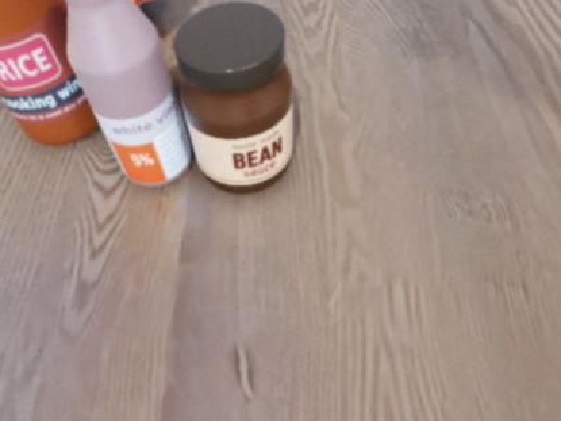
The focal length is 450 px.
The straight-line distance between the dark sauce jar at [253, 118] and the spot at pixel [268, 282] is nine centimetres.
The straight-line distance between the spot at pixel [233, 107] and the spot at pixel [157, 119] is five centimetres.
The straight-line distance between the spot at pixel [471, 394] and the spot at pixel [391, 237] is nine centimetres.
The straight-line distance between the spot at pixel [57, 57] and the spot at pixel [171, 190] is ten centimetres.
